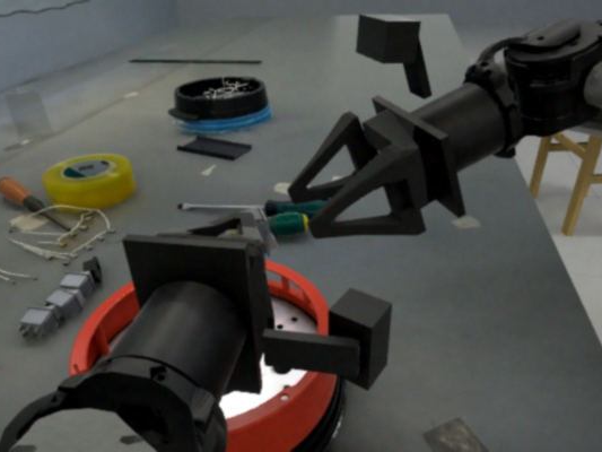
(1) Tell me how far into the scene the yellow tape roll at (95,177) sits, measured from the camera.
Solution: 29.2 in.
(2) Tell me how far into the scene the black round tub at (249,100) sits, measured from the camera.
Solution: 41.1 in.
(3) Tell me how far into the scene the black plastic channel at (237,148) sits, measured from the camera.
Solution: 37.4 in.
